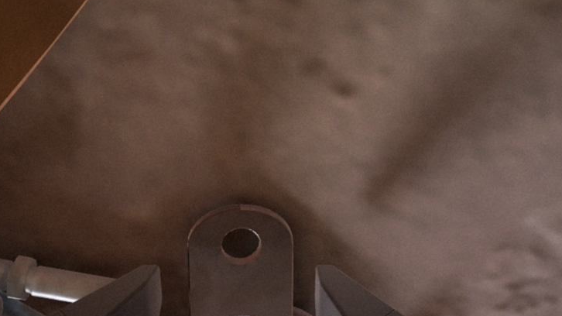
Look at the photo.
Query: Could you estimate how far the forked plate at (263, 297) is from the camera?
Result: 168 millimetres
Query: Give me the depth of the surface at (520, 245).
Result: 162 millimetres
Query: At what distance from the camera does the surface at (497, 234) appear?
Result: 161 millimetres
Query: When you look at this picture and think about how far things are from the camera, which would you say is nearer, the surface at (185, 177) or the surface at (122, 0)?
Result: the surface at (122, 0)
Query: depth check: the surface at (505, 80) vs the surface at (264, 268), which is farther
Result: the surface at (264, 268)
